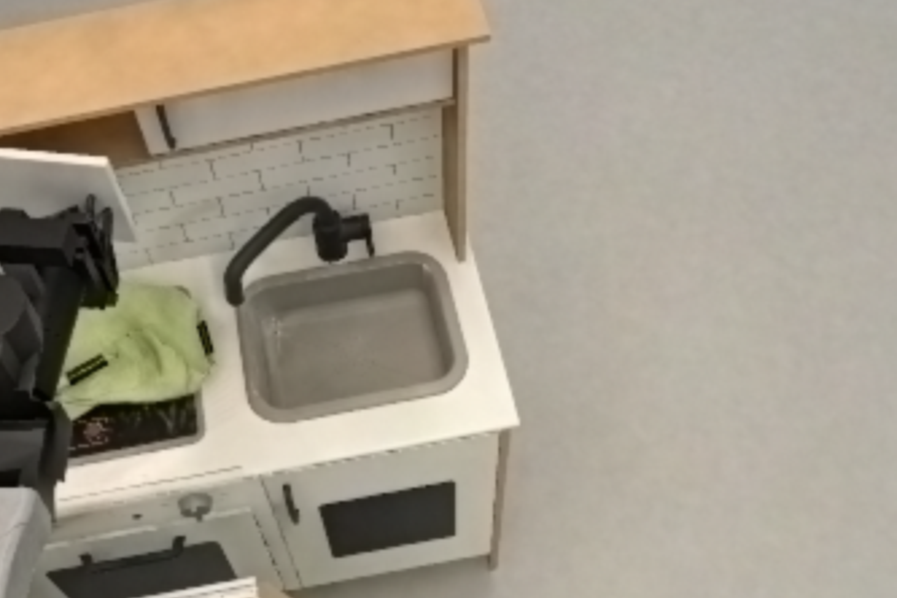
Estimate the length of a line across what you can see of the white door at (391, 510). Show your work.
True span ≈ 25.6 cm
Endpoints: (282, 531), (495, 491)
Span in the image = √((495 - 282)² + (531 - 491)²) = 217 px
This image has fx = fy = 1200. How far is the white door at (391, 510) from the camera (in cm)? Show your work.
Distance from the camera = focal length × true span / span in the image = 1200 × 25.6 / 217 = 141.6 cm
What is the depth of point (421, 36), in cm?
100.8
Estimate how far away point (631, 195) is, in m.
2.009
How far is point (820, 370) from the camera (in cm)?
180.1
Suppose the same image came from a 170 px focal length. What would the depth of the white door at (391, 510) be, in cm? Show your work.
Distance from the camera = focal length × true span / span in the image = 170 × 25.6 / 217 = 20.1 cm
